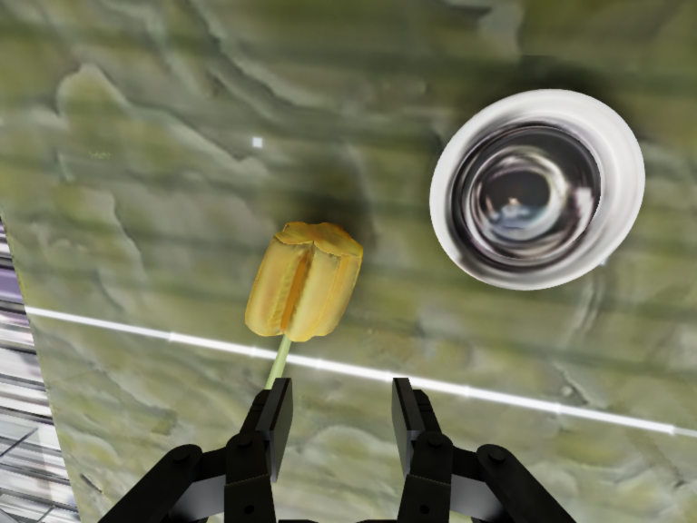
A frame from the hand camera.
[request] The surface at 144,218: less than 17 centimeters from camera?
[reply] No
